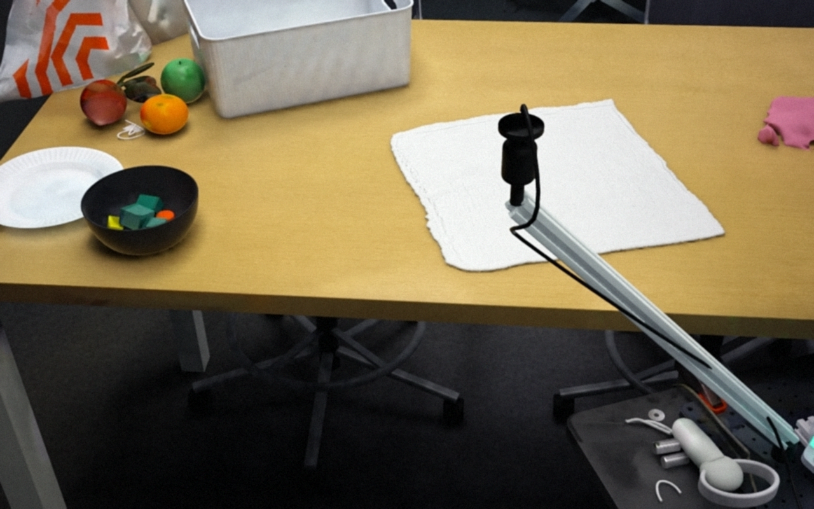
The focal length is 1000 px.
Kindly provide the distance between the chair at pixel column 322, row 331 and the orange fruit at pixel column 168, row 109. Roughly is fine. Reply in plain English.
They're about 0.9 metres apart.
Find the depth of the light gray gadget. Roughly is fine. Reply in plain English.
It's roughly 1.2 metres from the lens.
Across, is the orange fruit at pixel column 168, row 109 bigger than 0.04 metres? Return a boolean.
true
